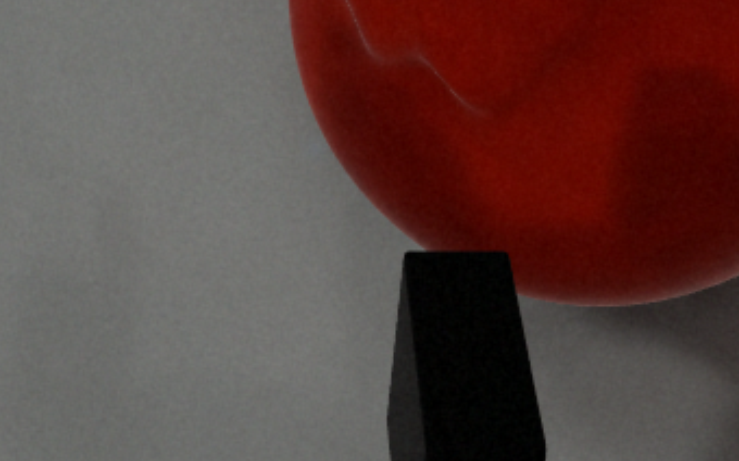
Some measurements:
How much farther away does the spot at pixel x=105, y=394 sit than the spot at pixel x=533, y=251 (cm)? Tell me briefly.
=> Something like 10.5 cm.
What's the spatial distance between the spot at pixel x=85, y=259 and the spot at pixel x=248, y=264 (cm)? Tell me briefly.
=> It's about 3.6 cm.
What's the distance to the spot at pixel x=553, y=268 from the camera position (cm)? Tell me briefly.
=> Close to 15.8 cm.
